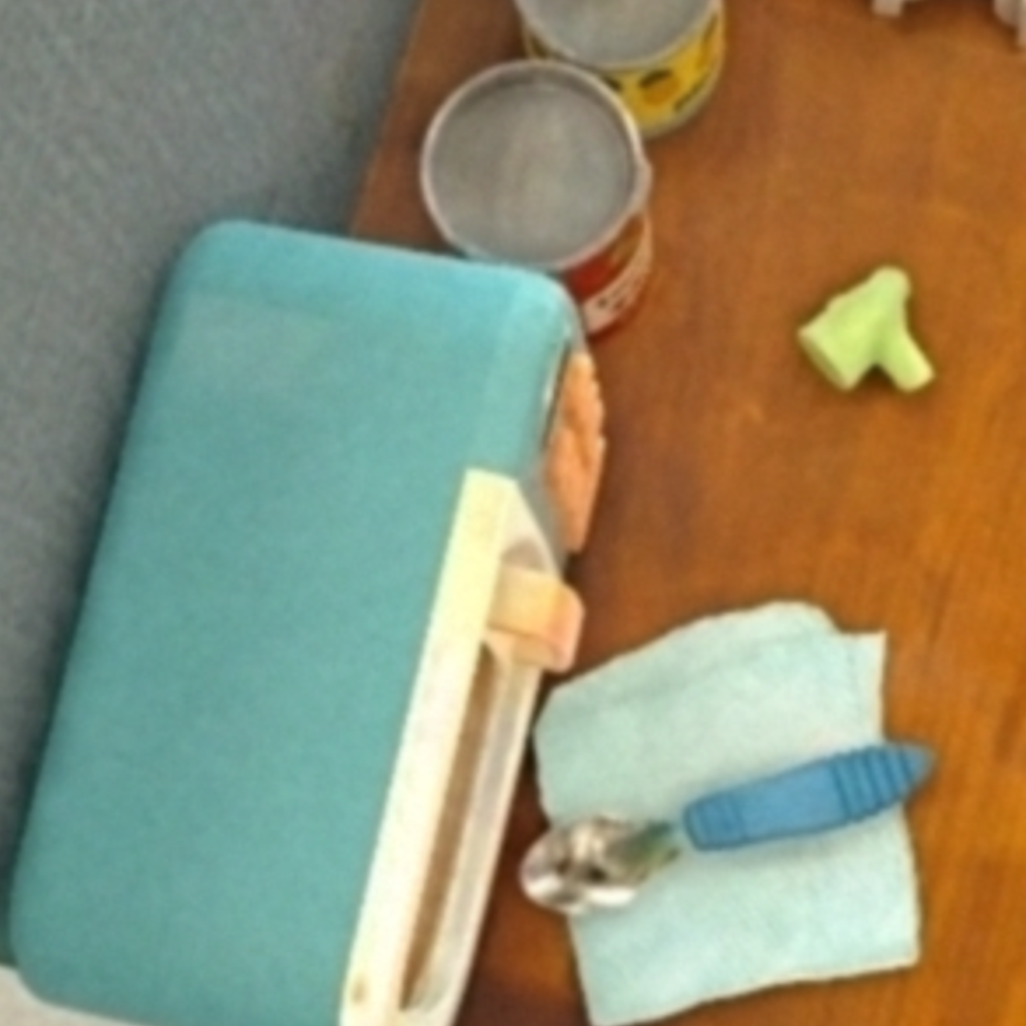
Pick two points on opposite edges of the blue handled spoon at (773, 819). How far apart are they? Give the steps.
Real span ≈ 12.9 cm
Endpoints: (522, 879), (920, 784)
Span in the image = sqrt((920 - 522)^2 + (879 - 784)^2) = 409 px
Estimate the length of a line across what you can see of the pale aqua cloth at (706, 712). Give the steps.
Real span ≈ 11.9 cm
Endpoints: (539, 774), (885, 647)
Span in the image = sqrt((885 - 539)^2 + (774 - 647)^2) = 369 px
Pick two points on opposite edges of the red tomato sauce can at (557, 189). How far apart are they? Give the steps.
Real span ≈ 7.9 cm
Endpoints: (438, 113), (650, 249)
Span in the image = sqrt((650 - 438)^2 + (249 - 113)^2) = 252 px
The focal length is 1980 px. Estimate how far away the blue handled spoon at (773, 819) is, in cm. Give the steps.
Distance from the camera = focal length * real span / span in the image = 1980 * 12.9 / 409 = 62.4 cm
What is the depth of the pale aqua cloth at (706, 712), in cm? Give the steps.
Distance from the camera = focal length * real span / span in the image = 1980 * 11.9 / 369 = 63.9 cm
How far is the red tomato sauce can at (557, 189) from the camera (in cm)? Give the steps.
Distance from the camera = focal length * real span / span in the image = 1980 * 7.9 / 252 = 62.1 cm
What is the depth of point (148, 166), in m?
0.51
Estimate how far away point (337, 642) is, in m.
0.50
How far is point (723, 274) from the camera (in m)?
0.66
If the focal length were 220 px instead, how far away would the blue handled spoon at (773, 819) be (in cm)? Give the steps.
Distance from the camera = focal length * real span / span in the image = 220 * 12.9 / 409 = 6.9 cm
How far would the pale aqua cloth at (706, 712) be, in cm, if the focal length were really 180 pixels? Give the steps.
Distance from the camera = focal length * real span / span in the image = 180 * 11.9 / 369 = 5.8 cm
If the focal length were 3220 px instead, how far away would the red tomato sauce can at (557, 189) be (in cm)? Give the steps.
Distance from the camera = focal length * real span / span in the image = 3220 * 7.9 / 252 = 100.9 cm
